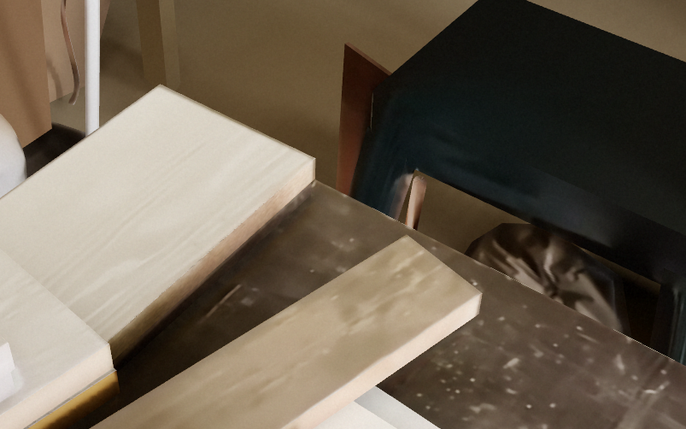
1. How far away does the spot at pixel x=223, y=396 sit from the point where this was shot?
556 mm
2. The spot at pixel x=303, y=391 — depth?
560 mm
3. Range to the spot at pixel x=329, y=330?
590 mm
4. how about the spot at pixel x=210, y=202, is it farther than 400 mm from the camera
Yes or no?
Yes
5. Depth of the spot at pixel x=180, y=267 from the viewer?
645 mm
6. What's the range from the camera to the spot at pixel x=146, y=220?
673 mm
